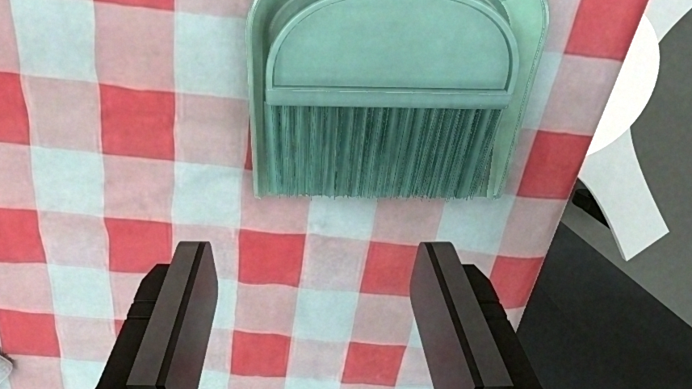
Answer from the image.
Measured left/right from the fingertips, pixel 537,236 sits 5.6 inches right.
Measured left/right from the fingertips, the green brush located at 371,35 sits 1.1 inches right.
Measured left/right from the fingertips, pixel 127,290 sits 4.7 inches left.
Measured left/right from the fingertips, pixel 346,150 sits 0.8 inches right.
Ignoring sideways offset, the green brush located at 371,35 is ahead of the fingertips along the gripper's pointing direction by 4.6 inches.
The forward offset of pixel 537,236 from the gripper's fingertips along the approach axis is 4.6 inches.
